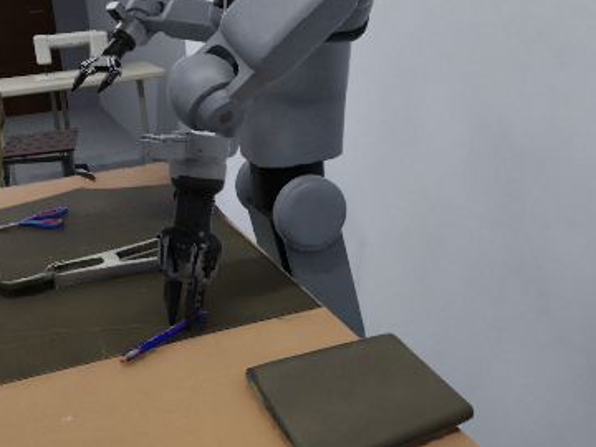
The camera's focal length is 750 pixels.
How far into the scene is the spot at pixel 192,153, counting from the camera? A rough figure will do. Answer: 91 cm
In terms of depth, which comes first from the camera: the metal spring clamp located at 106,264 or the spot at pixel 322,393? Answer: the spot at pixel 322,393
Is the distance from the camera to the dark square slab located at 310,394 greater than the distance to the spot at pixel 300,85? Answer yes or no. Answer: no
